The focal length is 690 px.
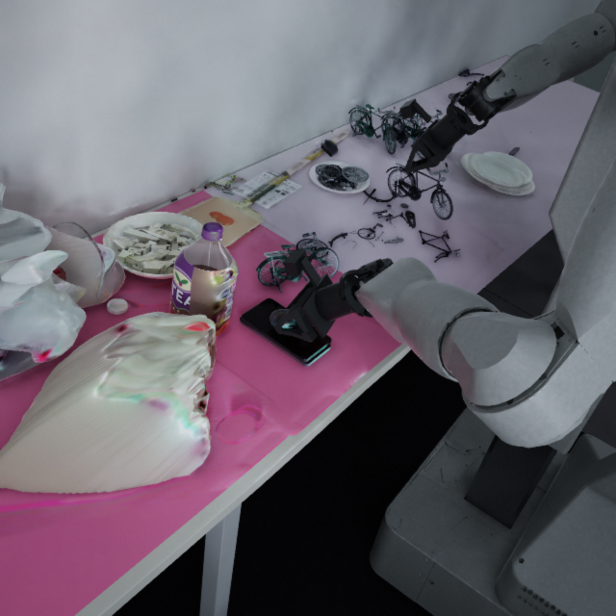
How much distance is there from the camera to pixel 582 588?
134.7 cm

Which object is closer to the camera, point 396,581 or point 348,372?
point 348,372

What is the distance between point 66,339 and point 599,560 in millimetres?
1083

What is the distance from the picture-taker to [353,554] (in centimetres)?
175.3

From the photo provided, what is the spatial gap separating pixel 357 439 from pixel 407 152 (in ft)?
2.722

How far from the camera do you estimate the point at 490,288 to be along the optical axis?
269.1 cm

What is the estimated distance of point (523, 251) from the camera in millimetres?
1565

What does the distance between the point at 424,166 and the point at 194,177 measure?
50.8 centimetres

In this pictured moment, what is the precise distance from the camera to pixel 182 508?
0.962 m

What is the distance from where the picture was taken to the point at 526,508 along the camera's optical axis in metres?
1.635

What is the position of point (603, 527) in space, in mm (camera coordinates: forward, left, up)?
(1379, -587, -437)

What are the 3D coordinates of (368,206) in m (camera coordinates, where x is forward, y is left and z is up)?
(1.619, -0.140, 0.237)

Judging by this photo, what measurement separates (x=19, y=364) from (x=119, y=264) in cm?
29.6

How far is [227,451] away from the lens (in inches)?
41.09

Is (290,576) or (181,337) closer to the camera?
(181,337)

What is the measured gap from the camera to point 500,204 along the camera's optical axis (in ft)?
5.608

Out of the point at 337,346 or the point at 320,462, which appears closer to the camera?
the point at 337,346
